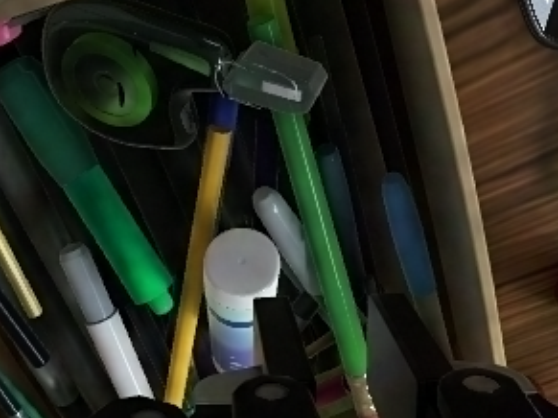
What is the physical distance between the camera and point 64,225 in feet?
1.00

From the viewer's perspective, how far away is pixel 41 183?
30.0 centimetres

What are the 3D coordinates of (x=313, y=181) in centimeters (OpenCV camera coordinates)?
(1.0, -0.8, 25.5)

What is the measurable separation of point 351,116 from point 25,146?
11.0 cm

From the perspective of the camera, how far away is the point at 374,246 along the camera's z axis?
0.32 meters

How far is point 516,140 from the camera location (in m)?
0.33

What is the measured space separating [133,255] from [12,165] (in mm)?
57

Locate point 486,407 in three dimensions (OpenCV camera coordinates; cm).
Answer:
(2.8, 2.7, 12.2)

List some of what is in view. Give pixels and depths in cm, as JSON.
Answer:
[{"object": "green highlighter", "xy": [94, 196], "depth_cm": 26.7}, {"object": "yellow pencil", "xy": [192, 296], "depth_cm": 28.2}, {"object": "green pencil", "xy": [349, 328], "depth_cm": 28.4}, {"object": "correction tape dispenser", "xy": [148, 98], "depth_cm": 24.3}]

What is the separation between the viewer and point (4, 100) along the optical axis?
260 millimetres

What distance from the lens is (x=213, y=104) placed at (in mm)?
251

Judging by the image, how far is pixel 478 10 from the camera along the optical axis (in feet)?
0.99

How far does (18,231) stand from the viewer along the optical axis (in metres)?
0.31
